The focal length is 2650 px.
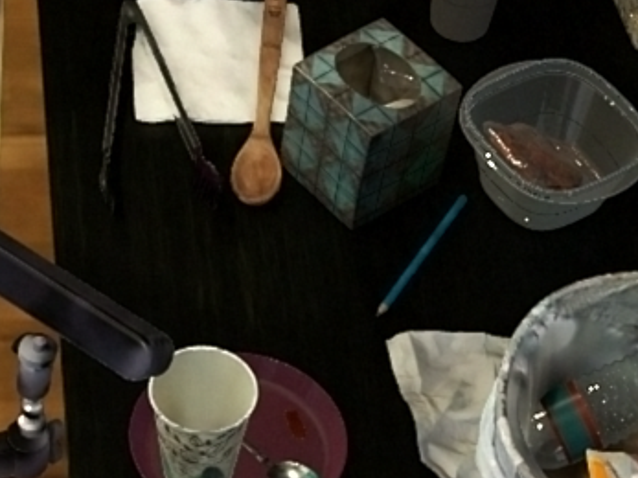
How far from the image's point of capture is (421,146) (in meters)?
2.444

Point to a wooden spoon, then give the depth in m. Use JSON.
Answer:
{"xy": [258, 179], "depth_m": 2.490}

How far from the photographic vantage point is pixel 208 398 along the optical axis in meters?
2.241

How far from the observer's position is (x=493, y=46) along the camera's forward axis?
265.2cm

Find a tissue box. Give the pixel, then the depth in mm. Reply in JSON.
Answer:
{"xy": [392, 160], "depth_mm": 2425}

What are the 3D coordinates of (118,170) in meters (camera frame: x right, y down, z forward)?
(-0.189, -0.065, 2.488)

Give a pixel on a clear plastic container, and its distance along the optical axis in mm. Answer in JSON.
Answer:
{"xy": [631, 151], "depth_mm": 2489}

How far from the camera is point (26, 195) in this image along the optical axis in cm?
344.0

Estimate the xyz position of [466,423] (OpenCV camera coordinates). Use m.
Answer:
(0.128, 0.161, 2.315)

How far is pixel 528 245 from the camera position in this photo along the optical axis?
2478 millimetres

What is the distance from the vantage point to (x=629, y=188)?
8.335ft

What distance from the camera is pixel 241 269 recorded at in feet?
7.944

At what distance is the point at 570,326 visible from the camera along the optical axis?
6.788ft
